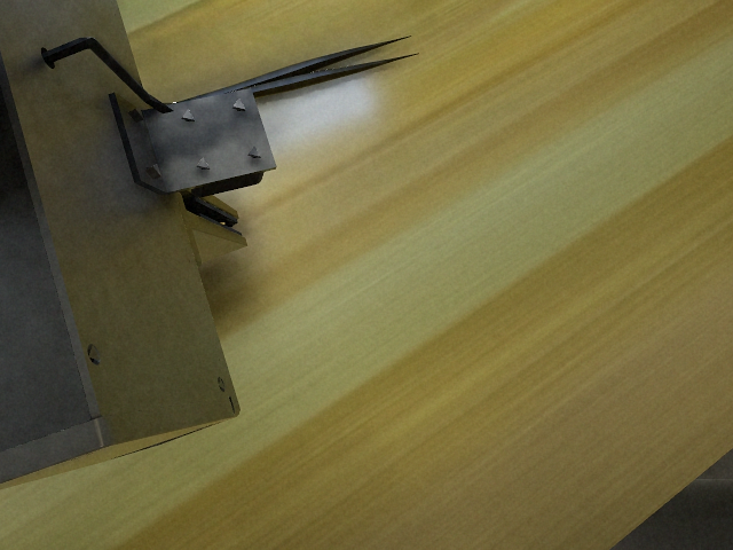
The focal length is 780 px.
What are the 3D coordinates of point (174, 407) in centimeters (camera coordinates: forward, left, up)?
(19.1, 4.7, -3.2)

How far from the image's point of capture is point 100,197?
0.627 feet

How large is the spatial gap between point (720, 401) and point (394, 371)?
0.172m

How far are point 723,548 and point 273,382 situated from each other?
412 millimetres

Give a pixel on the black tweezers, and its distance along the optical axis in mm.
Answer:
(293, 81), 396 mm

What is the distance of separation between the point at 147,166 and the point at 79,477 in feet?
0.584

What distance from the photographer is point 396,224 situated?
39.5 cm

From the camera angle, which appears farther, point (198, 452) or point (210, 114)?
point (198, 452)

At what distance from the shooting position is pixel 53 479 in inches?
13.35

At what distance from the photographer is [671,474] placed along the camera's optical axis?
38.8 centimetres

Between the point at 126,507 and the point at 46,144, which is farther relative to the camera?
the point at 126,507

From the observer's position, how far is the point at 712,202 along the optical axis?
16.95 inches

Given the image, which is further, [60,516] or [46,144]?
[60,516]

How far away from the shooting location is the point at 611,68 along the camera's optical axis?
1.445 ft

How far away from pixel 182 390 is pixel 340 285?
0.188 m

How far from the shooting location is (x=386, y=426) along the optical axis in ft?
1.212

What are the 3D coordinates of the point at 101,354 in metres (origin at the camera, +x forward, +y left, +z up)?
(0.165, 0.056, -0.017)

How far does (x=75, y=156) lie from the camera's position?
0.186 metres
